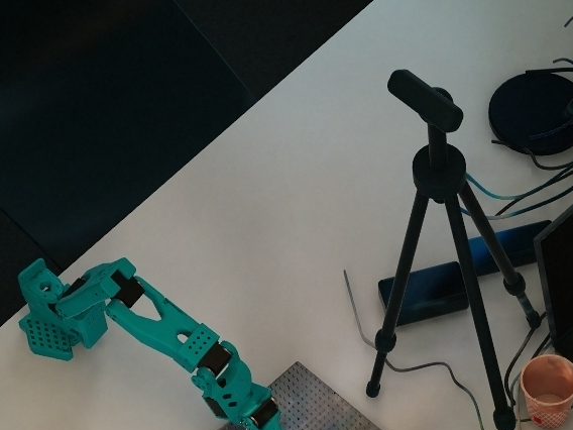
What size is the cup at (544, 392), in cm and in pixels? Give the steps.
True size ≈ 9.4 cm
Endpoints: (533, 423), (559, 356)
Size in the image = √((559 - 533)² + (423 - 356)²) = 72 px
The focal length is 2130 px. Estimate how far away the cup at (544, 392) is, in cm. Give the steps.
Distance from the camera = focal length · true size / size in the image = 2130 · 9.4 / 72 = 278.1 cm
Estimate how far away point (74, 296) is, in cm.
261.0
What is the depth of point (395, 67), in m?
3.019
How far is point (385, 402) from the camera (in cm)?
269.5
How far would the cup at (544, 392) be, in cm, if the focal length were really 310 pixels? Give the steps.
Distance from the camera = focal length · true size / size in the image = 310 · 9.4 / 72 = 40.5 cm
